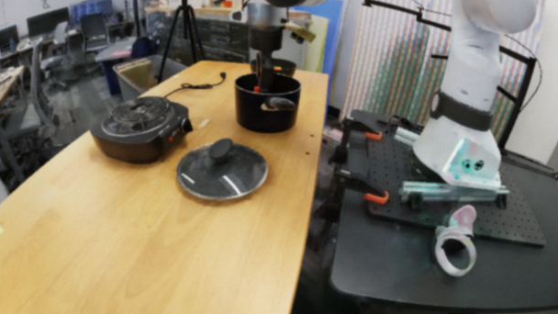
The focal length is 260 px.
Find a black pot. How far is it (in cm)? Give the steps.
Pixel: (252, 115)
Edge pixels: (235, 102), (299, 104)
Apparent size = √((299 - 235)² + (104 - 102)²) = 64 px
True size ≈ 15.2 cm
Distance from the camera = focal length × true size / apparent size = 260 × 15.2 / 64 = 61.8 cm
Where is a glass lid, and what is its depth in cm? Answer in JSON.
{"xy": [233, 174], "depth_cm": 43.8}
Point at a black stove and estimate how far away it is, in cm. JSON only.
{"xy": [148, 126], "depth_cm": 54.6}
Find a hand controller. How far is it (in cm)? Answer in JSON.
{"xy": [458, 230], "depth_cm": 29.5}
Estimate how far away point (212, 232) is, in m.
0.365
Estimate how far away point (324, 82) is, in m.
0.956
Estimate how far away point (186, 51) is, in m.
2.084
